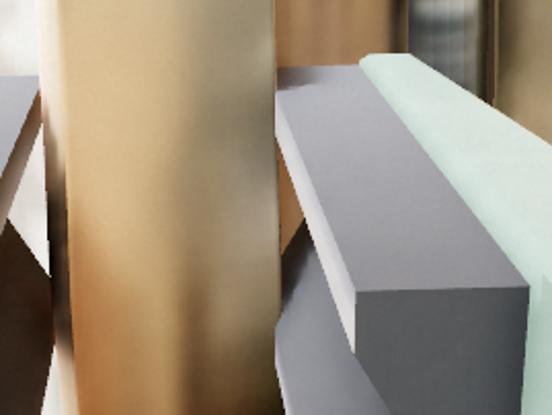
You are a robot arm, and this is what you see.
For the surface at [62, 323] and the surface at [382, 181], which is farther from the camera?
the surface at [62, 323]
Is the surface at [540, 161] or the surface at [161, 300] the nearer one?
the surface at [540, 161]
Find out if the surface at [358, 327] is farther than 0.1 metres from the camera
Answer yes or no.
no
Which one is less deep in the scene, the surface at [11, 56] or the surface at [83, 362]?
the surface at [83, 362]
